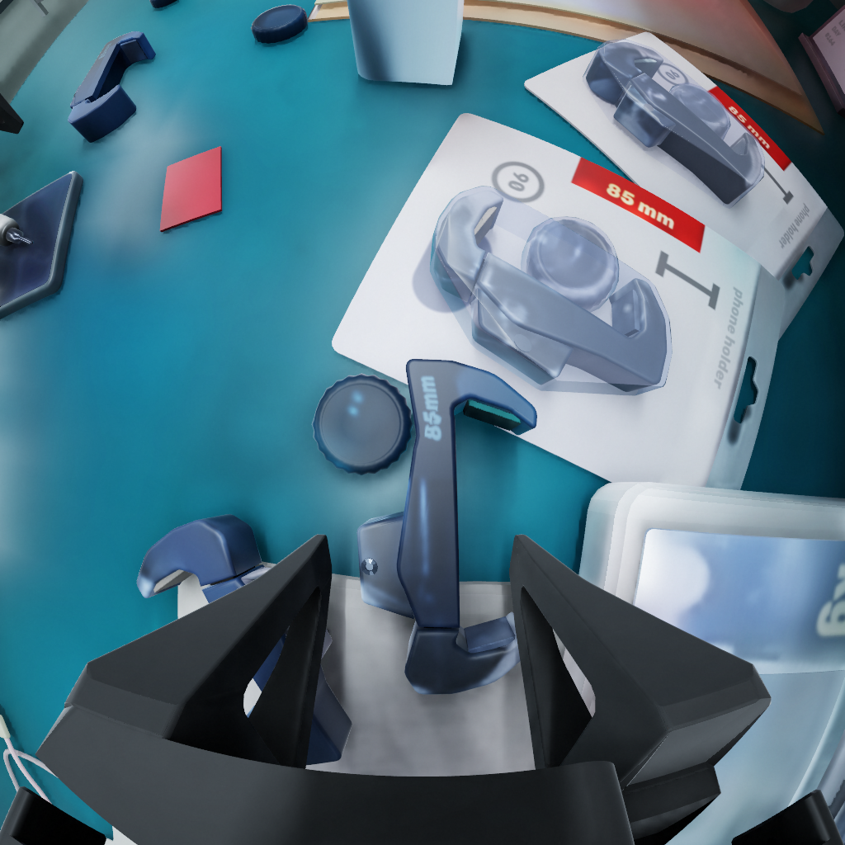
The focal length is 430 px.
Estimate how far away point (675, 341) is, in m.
0.144
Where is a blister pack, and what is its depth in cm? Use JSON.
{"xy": [602, 297], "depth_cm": 12.4}
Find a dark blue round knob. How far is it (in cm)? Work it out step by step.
Location: (361, 431)
Opposite edges: (343, 470), (383, 378)
Size in pixels = √((383 − 343)² + (470 − 378)²) = 100 px
Actual size ≈ 3.1 cm
Distance from the camera = focal length × actual size / size in pixels = 430 × 3.1 / 100 = 13.3 cm
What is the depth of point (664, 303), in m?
0.145
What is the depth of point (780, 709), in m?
0.077
